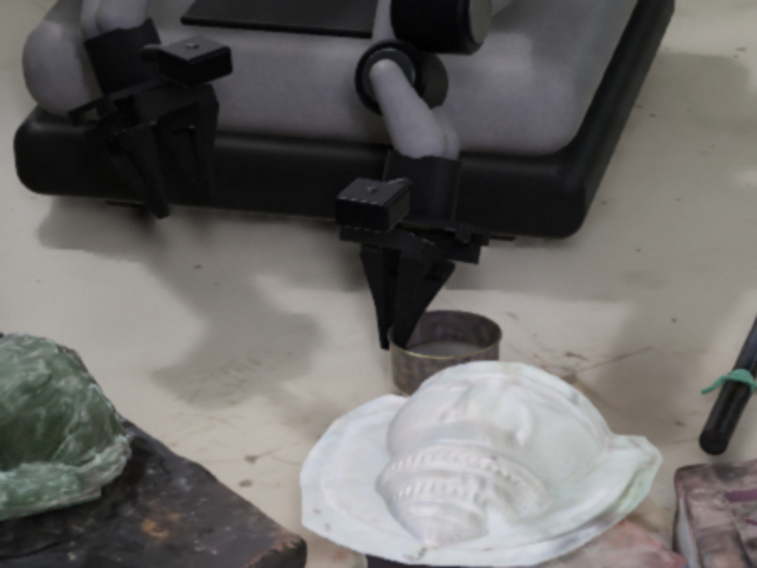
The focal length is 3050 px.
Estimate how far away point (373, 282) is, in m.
2.245
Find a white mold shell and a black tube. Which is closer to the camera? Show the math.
White mold shell: pixel (553, 467), depth ≈ 204.7 cm
Black tube: pixel (722, 422), depth ≈ 225.9 cm
Compare the depths: 204.7 < 225.9
Closer to the camera: white mold shell
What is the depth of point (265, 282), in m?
2.507
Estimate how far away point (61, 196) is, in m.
2.567
